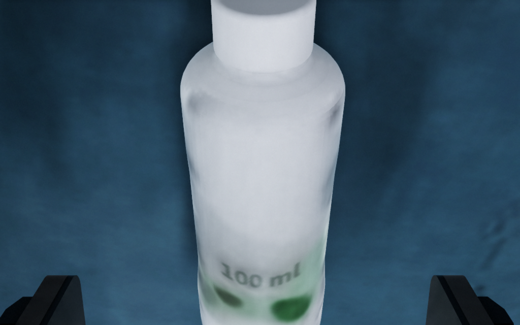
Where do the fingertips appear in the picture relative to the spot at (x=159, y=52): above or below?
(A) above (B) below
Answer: B
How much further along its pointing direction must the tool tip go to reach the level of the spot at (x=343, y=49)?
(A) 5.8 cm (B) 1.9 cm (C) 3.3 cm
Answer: B
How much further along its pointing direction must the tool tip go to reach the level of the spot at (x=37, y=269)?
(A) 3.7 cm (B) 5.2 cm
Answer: B
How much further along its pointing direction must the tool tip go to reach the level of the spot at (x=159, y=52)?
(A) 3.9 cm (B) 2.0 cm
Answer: B
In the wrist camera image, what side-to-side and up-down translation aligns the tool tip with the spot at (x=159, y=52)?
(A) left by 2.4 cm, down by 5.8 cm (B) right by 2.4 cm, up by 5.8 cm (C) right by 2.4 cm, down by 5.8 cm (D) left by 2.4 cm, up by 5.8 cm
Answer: D
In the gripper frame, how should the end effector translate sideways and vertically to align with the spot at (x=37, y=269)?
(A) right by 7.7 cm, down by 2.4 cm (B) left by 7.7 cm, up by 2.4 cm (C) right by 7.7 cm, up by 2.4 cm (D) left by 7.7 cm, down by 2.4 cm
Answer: D
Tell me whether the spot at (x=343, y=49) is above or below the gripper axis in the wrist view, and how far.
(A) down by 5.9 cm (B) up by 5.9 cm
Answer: B
